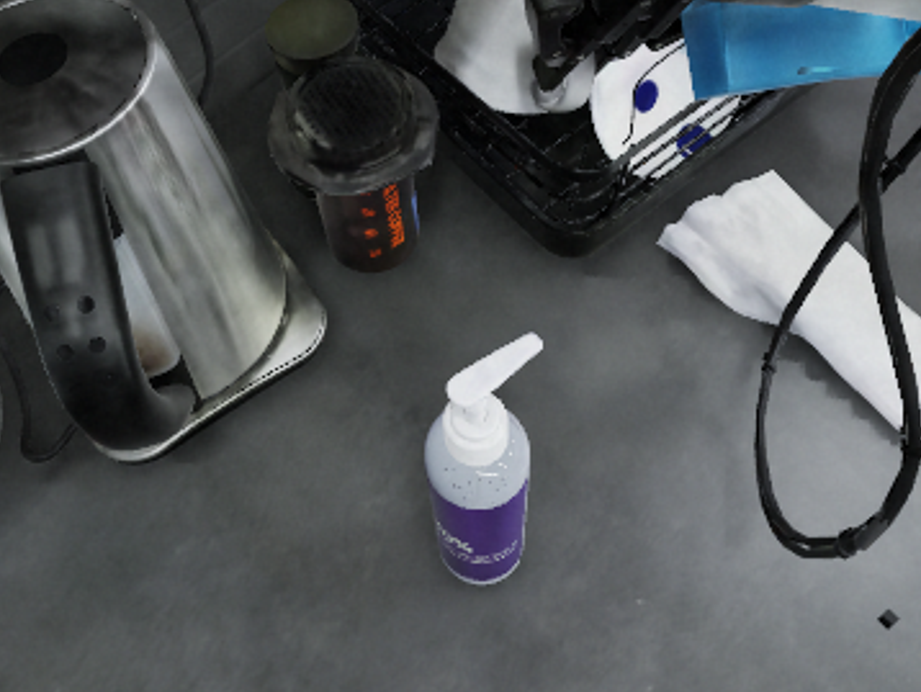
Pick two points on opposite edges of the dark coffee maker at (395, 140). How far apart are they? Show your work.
Actual size ≈ 8.8 cm
Opposite edges: (314, 191), (439, 113)
Size in the image = √((439 − 314)² + (191 − 113)²) = 147 px
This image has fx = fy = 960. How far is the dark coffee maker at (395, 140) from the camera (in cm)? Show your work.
Distance from the camera = focal length × actual size / size in the image = 960 × 8.8 / 147 = 57.5 cm
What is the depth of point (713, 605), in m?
0.510
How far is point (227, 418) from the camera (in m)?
0.599
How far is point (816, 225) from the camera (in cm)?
62.8
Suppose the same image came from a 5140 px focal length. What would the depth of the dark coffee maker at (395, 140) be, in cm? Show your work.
Distance from the camera = focal length × actual size / size in the image = 5140 × 8.8 / 147 = 307.7 cm
